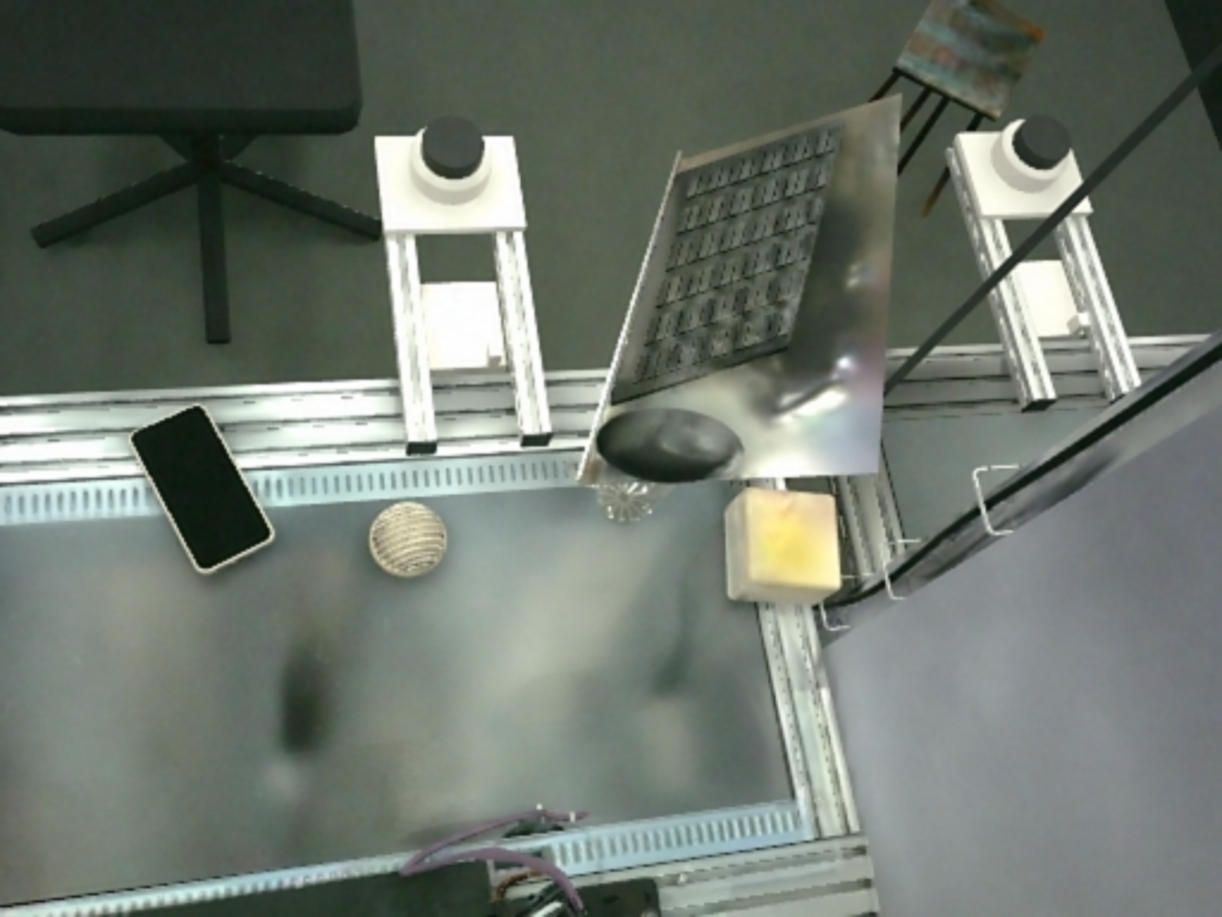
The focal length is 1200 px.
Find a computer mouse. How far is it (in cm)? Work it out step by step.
Position in the image: (688, 447)
Opposite edges: (596, 445), (742, 445)
Span in pixels = 742 - 596 = 146 px
Actual span ≈ 10.6 cm
Distance from the camera = focal length · actual span / span in pixels = 1200 · 10.6 / 146 = 87.1 cm
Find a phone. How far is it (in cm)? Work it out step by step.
Position in the image: (199, 509)
Opposite edges: (164, 418), (239, 558)
Span in pixels = √((239 - 164)² + (558 - 418)²) = 159 px
Actual span ≈ 16.1 cm
Distance from the camera = focal length · actual span / span in pixels = 1200 · 16.1 / 159 = 121.5 cm
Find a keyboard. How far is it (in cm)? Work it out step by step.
Position in the image: (724, 280)
Opposite edges: (656, 240), (804, 283)
Span in pixels = √((804 - 656)² + (283 - 240)²) = 154 px
Actual span ≈ 12.3 cm
Distance from the camera = focal length · actual span / span in pixels = 1200 · 12.3 / 154 = 95.8 cm
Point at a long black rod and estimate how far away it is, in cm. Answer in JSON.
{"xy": [1206, 359], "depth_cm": 68.1}
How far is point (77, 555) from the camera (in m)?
1.109
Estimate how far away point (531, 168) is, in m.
2.286
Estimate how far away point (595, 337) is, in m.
2.180
